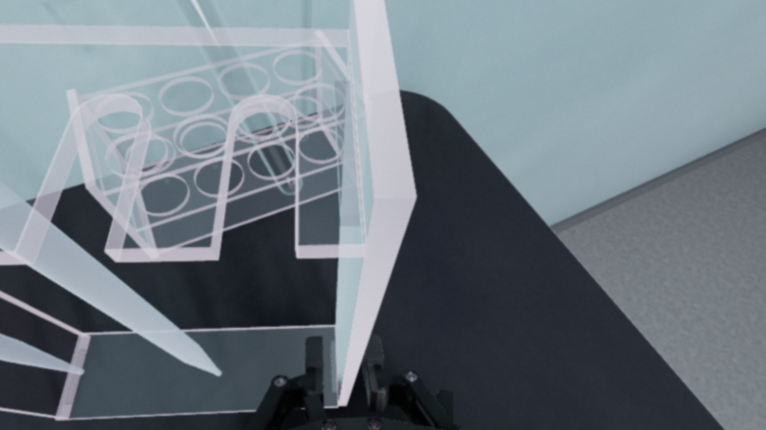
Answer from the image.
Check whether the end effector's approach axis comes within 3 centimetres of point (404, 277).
no
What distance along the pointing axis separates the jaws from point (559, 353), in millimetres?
~27 millimetres
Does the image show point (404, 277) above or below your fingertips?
above
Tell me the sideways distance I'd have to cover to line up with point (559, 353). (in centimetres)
right 13.5 centimetres
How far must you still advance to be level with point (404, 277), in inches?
~2.8 inches
